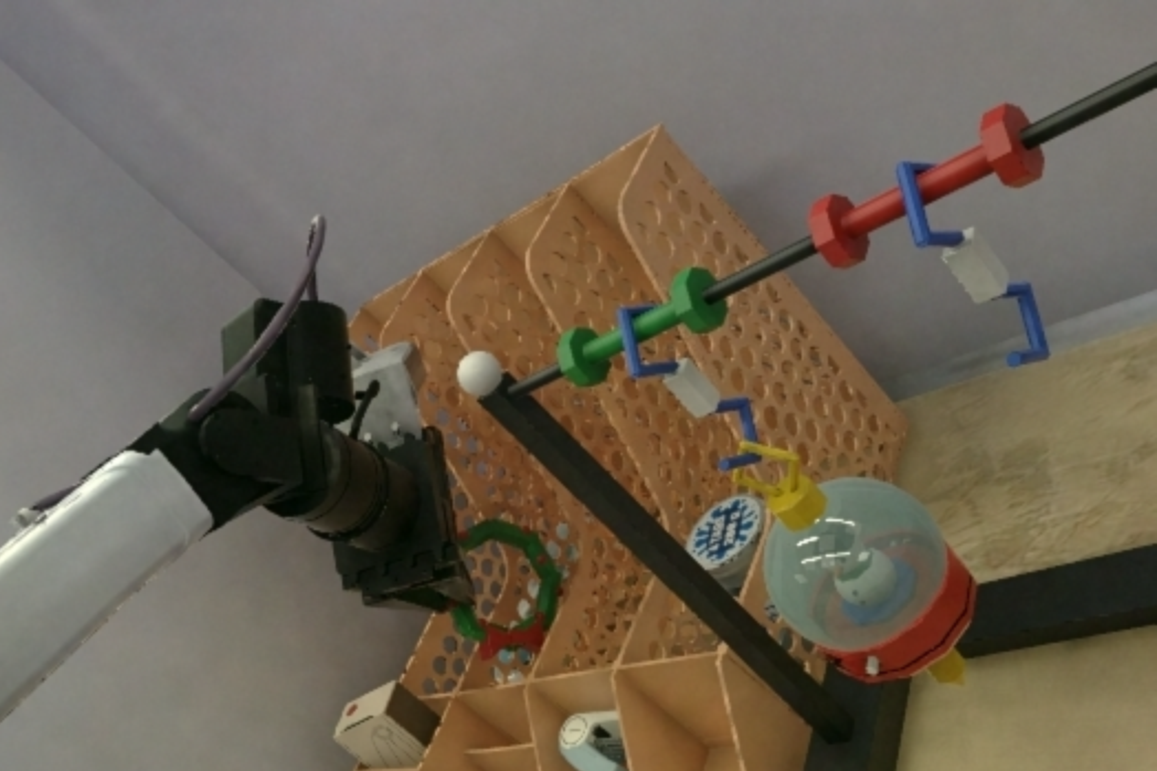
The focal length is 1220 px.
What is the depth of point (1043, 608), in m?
0.63
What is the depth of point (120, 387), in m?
0.89
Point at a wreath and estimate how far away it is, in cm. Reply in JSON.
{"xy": [528, 637], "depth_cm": 82.7}
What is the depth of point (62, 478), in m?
0.85
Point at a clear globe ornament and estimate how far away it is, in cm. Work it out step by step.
Position in the image: (822, 546)
Edges: (778, 448), (917, 658)
Size in pixels = √((917 − 778)² + (658 − 448)²) = 252 px
True size ≈ 11.4 cm
Distance = focal length × true size / size in pixels = 1220 × 11.4 / 252 = 55.2 cm
